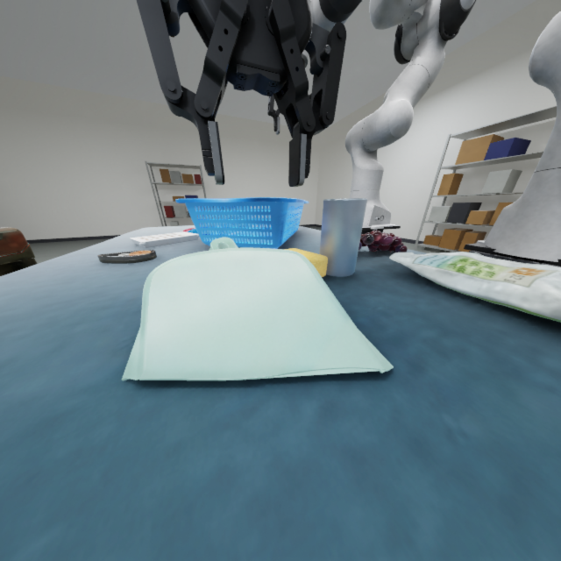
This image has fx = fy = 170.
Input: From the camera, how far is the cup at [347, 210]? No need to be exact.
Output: 8 in
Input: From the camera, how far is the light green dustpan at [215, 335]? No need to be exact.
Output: 4 in
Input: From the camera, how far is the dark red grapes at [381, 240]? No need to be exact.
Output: 12 in
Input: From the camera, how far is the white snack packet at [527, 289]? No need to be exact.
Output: 5 in
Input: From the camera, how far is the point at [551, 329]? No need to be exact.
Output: 5 in
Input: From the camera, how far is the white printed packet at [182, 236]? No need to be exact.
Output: 19 in
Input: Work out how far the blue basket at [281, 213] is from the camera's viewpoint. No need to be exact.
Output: 13 in
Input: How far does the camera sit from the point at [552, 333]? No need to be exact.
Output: 5 in
